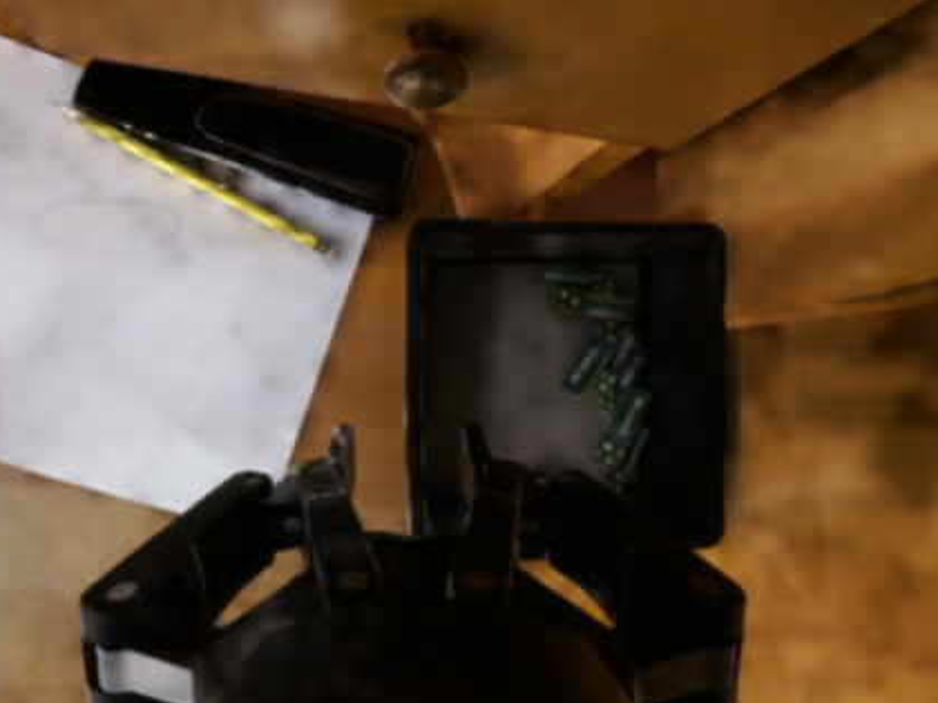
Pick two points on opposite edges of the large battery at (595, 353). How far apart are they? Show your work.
Real span ~ 5.0 cm
Edges: (570, 392), (617, 321)
Apparent span = sqrt((617 - 570)**2 + (392 - 321)**2) = 85 px
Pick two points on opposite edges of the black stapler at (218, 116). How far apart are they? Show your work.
Real span ~ 19.2 cm
Edges: (83, 71), (410, 180)
Apparent span = sqrt((410 - 83)**2 + (180 - 71)**2) = 345 px
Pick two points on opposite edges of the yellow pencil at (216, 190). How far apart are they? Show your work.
Real span ~ 18.3 cm
Edges: (51, 102), (338, 256)
Apparent span = sqrt((338 - 51)**2 + (256 - 102)**2) = 326 px
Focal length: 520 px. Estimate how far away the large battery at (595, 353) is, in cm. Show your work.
Depth = focal length * real span / apparent span = 520 * 5.0 / 85 = 30.6 cm
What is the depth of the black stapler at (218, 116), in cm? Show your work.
Depth = focal length * real span / apparent span = 520 * 19.2 / 345 = 28.9 cm
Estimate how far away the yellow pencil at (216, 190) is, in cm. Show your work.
Depth = focal length * real span / apparent span = 520 * 18.3 / 326 = 29.2 cm
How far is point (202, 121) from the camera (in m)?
0.276
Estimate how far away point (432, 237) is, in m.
0.257
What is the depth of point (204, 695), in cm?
8.9
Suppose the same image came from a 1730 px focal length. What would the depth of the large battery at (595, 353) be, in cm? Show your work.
Depth = focal length * real span / apparent span = 1730 * 5.0 / 85 = 101.8 cm
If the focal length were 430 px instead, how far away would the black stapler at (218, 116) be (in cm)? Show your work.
Depth = focal length * real span / apparent span = 430 * 19.2 / 345 = 23.9 cm
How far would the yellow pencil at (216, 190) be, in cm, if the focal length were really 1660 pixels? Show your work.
Depth = focal length * real span / apparent span = 1660 * 18.3 / 326 = 93.2 cm
